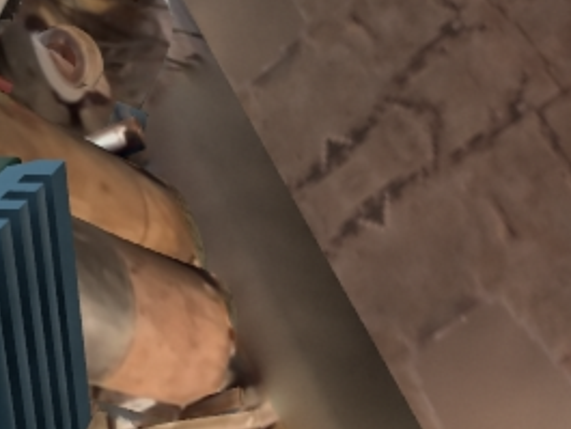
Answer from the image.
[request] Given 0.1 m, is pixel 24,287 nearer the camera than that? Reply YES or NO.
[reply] YES
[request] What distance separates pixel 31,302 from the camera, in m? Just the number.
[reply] 0.072
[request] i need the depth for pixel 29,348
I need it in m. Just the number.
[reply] 0.073
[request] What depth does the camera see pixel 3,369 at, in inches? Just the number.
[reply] 2.6
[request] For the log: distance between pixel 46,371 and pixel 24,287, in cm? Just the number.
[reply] 0.8
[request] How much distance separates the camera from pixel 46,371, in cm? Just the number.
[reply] 7.6
